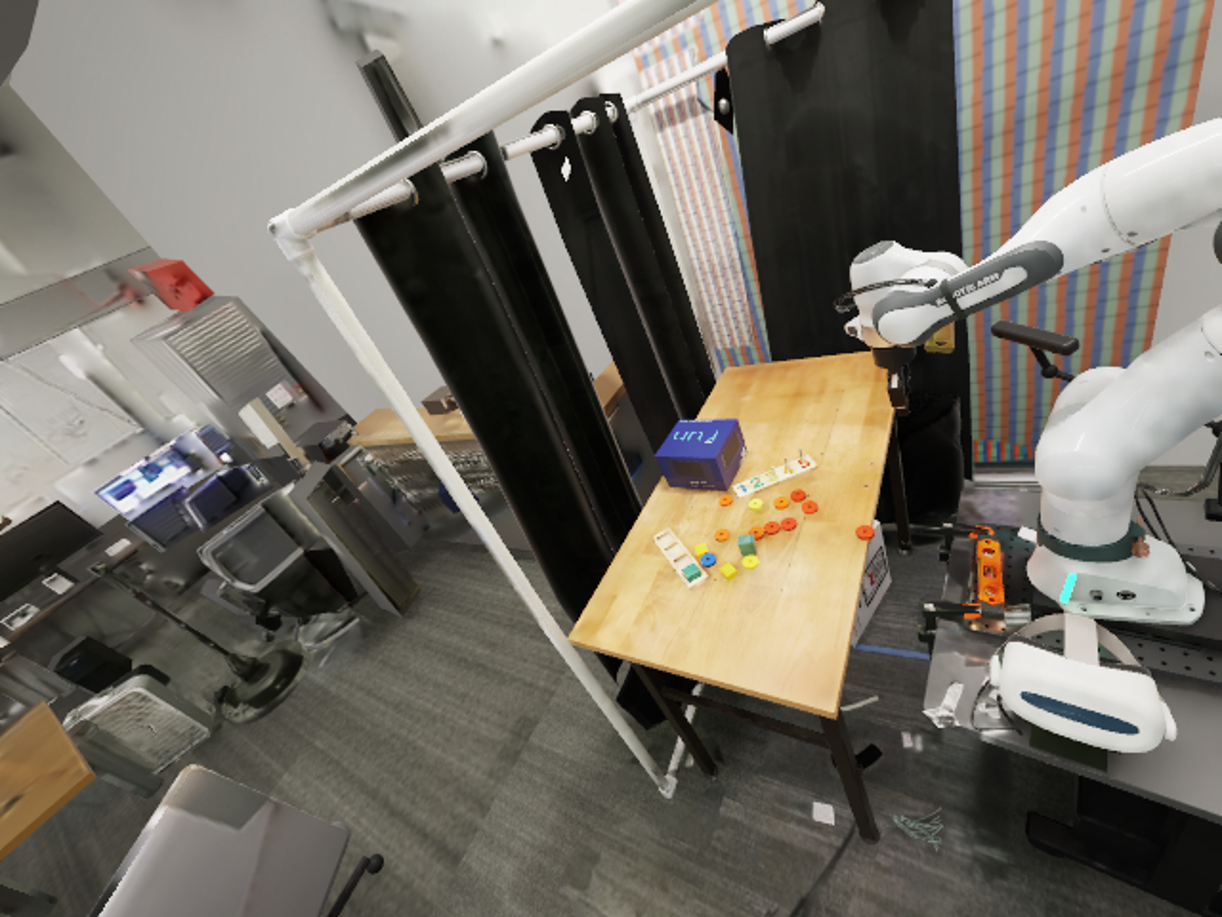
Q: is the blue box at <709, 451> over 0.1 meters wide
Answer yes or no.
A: Yes
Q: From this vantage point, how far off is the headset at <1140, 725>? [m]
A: About 0.65 meters
